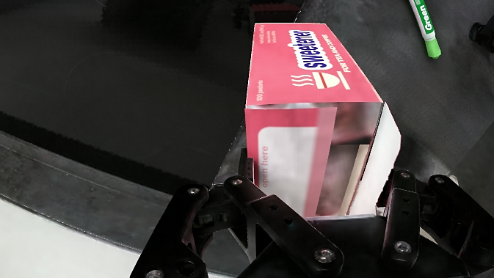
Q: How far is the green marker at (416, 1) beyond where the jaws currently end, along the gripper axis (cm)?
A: 13.0 centimetres
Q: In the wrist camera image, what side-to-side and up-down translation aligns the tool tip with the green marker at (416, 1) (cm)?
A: 14.8 centimetres right; 13.2 centimetres up
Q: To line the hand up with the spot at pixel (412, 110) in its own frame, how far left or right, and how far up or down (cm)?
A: 19.5 centimetres right; 1.1 centimetres down
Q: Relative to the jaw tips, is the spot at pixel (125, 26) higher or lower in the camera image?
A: higher
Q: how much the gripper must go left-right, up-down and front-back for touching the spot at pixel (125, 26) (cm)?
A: 18.1 centimetres left; 9.1 centimetres up; 14.9 centimetres forward
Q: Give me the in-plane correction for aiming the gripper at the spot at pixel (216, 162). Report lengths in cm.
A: 8.5 centimetres left; 10.5 centimetres down
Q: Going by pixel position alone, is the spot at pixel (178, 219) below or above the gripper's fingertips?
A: below
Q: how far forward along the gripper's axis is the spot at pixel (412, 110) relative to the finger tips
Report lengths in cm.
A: 18.0 centimetres
